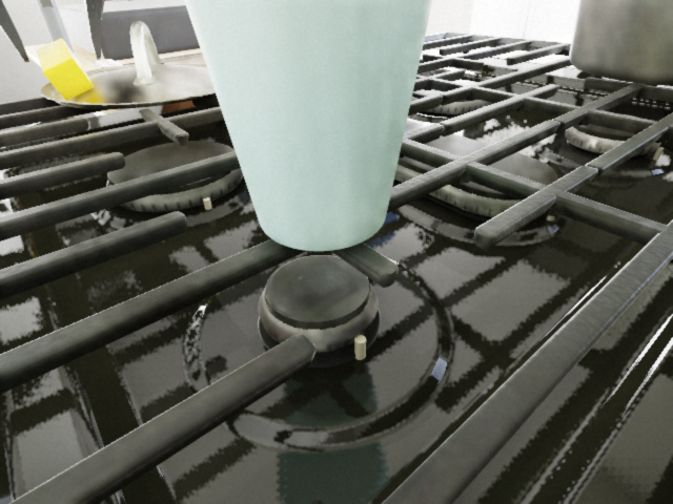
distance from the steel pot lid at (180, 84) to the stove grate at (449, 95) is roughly 25 cm
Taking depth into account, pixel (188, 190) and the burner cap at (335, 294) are 17 cm apart.
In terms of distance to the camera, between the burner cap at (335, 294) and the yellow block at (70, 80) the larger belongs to the yellow block.
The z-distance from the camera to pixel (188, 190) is 29 cm.
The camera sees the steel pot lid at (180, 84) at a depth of 37 cm.
